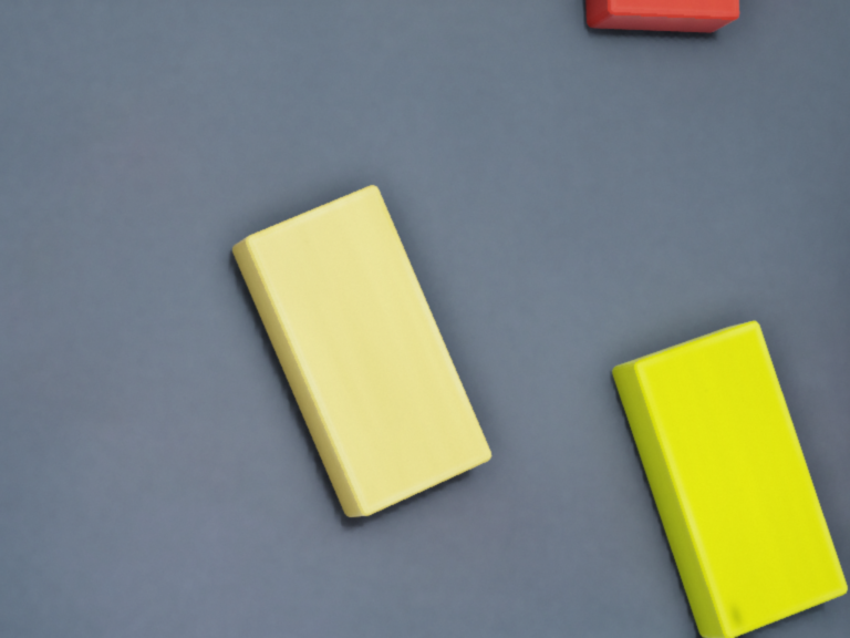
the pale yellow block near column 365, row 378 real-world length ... 6.1 cm
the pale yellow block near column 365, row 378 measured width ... 3.2 cm
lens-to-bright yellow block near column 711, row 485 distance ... 51.5 cm
